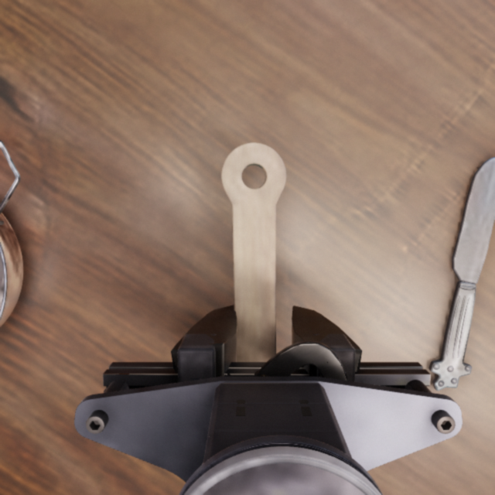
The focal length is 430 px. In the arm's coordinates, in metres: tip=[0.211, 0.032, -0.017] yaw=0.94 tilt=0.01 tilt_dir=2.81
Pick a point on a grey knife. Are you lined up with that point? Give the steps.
Grey knife: at (462, 310)
Spot straight below the gripper: (258, 312)
Gap right in the image ~ 0.101 m
Gap up in the image ~ 0.002 m
Image right, in the arm's axes = (cos(yaw), sin(yaw)) = (cos(0.94), sin(0.94)) = (0.590, 0.808)
Image up, in the arm's axes = (-sin(yaw), cos(yaw)) = (-0.808, 0.590)
Move = gap right * image right + gap up * image up = 0.101 * (0.590, 0.808) + 0.002 * (-0.808, 0.590) = (0.058, 0.083) m
Goal = tip + move = (0.211, 0.032) + (0.058, 0.083) = (0.269, 0.115) m
Distance to move = sqrt(0.058**2 + 0.083**2) = 0.101 m
Lined up (within 0.02 m)? 0.101 >= 0.02, so no
